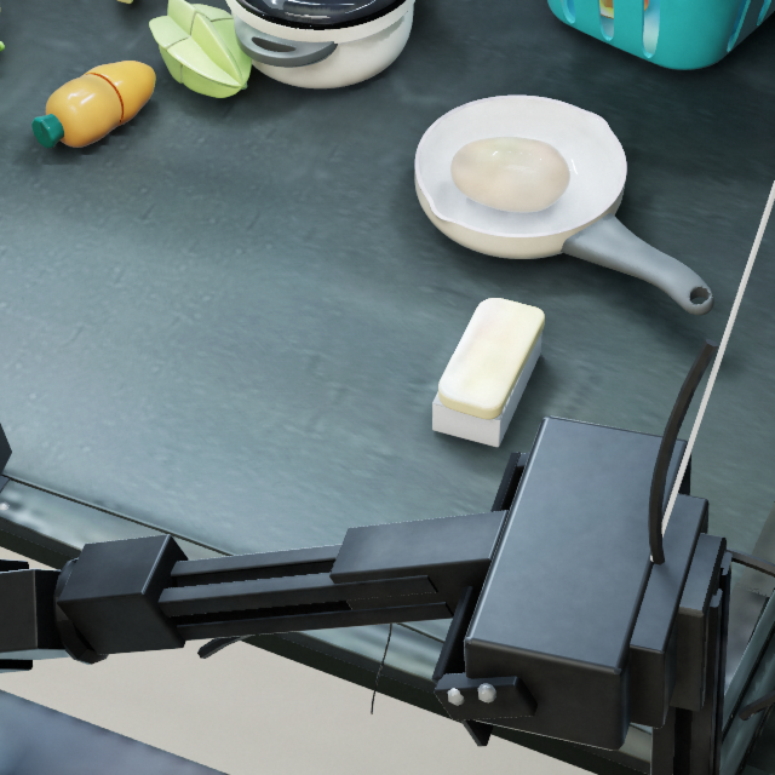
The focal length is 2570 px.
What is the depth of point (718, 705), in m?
0.82
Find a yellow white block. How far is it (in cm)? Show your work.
Position in the image: (481, 371)
Endpoints: (460, 341), (521, 372)
Span in the image = sqrt((521 - 460)^2 + (372 - 341)^2) = 68 px
Physical span ≈ 3.6 cm
Depth = focal length * physical span / span in the image = 2570 * 3.6 / 68 = 136.1 cm
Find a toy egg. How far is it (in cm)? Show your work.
Position in the image: (517, 168)
Endpoints: (450, 174), (570, 174)
Span in the image = 570 - 450 = 120 px
Physical span ≈ 6.6 cm
Depth = focal length * physical span / span in the image = 2570 * 6.6 / 120 = 141.3 cm
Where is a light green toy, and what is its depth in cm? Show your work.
Position in the image: (212, 47)
Endpoints: (193, 21), (230, 95)
Span in the image = sqrt((230 - 193)^2 + (95 - 21)^2) = 83 px
Physical span ≈ 4.9 cm
Depth = focal length * physical span / span in the image = 2570 * 4.9 / 83 = 151.7 cm
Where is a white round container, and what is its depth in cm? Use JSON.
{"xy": [327, 51], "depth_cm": 147.8}
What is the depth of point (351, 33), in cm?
147.6
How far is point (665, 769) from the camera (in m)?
0.83
